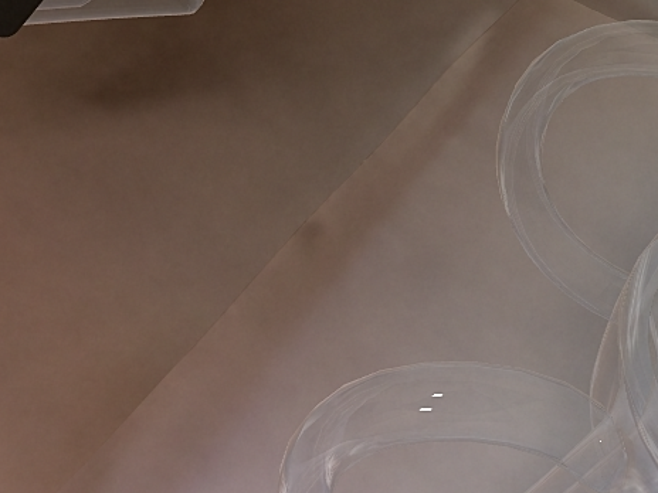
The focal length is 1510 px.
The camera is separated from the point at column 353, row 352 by 248 mm.
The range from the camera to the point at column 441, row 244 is 269 mm.
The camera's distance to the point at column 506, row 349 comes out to 254 mm.
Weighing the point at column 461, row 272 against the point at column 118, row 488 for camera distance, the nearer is the point at column 118, row 488.
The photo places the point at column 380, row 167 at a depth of 279 mm.
